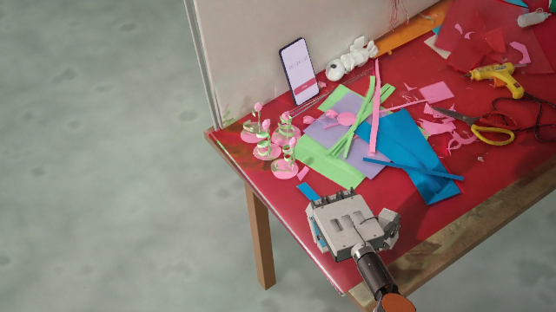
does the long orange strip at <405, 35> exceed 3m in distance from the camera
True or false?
False
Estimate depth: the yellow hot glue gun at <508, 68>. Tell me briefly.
2.11m from the camera.
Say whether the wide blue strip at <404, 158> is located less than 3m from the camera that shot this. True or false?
True
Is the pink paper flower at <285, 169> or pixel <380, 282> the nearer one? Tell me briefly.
Going with pixel <380, 282>.
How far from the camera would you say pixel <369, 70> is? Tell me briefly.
Approximately 2.16m.
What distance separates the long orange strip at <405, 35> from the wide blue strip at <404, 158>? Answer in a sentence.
I get 0.39m.
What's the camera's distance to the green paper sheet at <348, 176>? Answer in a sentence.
Its depth is about 1.97m.
